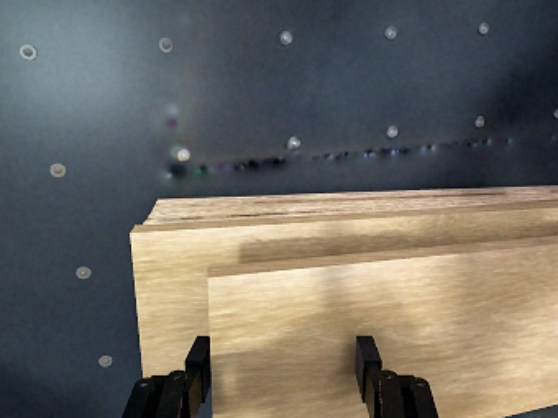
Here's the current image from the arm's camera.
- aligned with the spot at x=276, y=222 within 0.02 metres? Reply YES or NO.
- NO
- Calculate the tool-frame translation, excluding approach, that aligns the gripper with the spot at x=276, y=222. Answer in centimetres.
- Shift 0.6 centimetres left and 4.5 centimetres up.
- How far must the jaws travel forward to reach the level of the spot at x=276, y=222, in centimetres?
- Approximately 5.2 centimetres.
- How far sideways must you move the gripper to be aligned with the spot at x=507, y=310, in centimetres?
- About 10.8 centimetres right.
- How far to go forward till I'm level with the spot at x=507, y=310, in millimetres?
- Estimated 22 millimetres.
